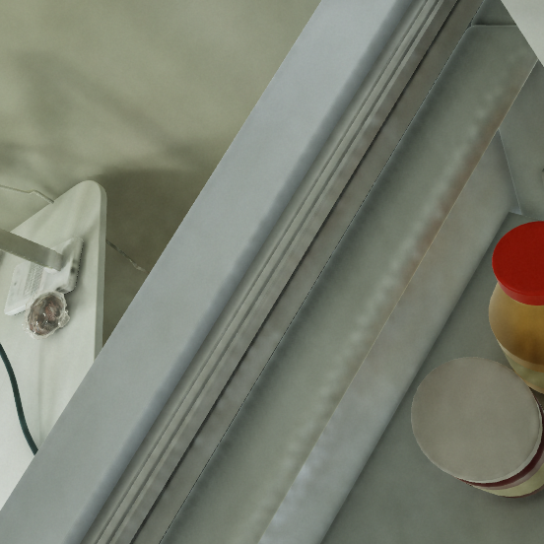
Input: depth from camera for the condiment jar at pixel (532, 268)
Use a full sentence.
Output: The condiment jar at pixel (532, 268) lies at roughly 232 mm from the camera.
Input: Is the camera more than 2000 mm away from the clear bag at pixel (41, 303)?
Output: no
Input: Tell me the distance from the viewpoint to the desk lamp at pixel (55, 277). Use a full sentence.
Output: The desk lamp at pixel (55, 277) lies at roughly 834 mm from the camera.
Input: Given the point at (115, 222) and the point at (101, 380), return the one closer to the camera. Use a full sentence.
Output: Between the point at (115, 222) and the point at (101, 380), the one that comes first in depth is the point at (101, 380).
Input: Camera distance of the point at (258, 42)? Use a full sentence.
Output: Looking through the camera, the point at (258, 42) is about 801 mm away.
